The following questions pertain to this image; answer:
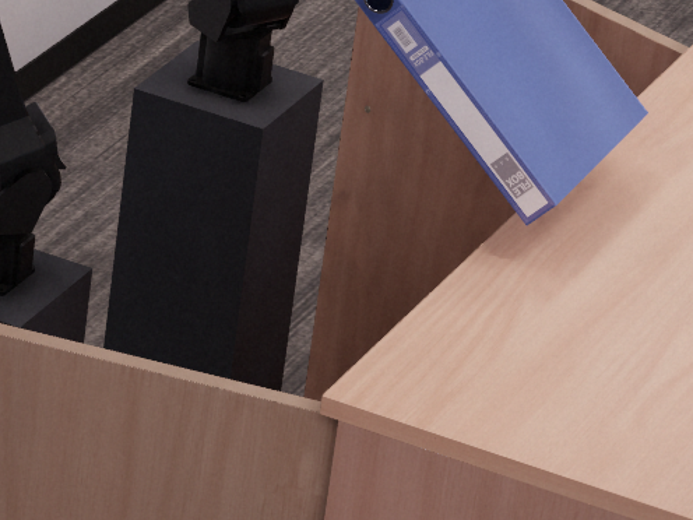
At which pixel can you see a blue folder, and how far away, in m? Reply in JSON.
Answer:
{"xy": [507, 23], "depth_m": 4.297}

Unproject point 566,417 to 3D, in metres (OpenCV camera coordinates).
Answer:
(0.182, 0.130, 4.003)

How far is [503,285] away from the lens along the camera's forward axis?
4199 millimetres

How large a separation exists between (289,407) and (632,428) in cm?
28.3

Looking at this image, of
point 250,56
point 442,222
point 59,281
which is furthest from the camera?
point 442,222

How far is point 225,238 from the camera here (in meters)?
4.739

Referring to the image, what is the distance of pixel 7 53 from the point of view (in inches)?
165.94

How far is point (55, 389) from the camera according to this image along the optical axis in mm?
4055

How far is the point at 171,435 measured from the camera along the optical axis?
4.044 m

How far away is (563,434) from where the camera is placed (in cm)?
397.7

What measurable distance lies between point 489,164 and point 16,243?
0.430 meters

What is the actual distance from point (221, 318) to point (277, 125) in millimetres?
208

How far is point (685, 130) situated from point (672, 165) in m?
0.080

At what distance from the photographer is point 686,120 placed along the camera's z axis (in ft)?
14.912

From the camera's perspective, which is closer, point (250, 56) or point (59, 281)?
point (59, 281)

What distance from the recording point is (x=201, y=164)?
4718mm

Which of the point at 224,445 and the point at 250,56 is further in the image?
the point at 250,56

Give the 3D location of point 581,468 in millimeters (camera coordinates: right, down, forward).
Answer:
(191, 169, 3929)
